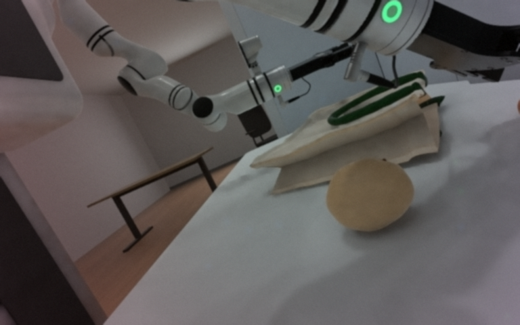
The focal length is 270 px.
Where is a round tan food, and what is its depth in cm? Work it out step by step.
Pixel: (368, 192)
Endpoints: (333, 216), (404, 170)
Size in the image = sqrt((404 - 333)^2 + (216 - 170)^2) = 85 px
True size: about 5.9 cm
Depth = focal length * true size / size in the image = 270 * 5.9 / 85 = 18.7 cm
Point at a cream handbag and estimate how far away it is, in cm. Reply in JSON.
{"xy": [342, 120], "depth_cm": 42.0}
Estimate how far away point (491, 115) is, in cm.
32.1
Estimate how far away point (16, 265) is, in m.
0.41
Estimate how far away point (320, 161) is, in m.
0.38
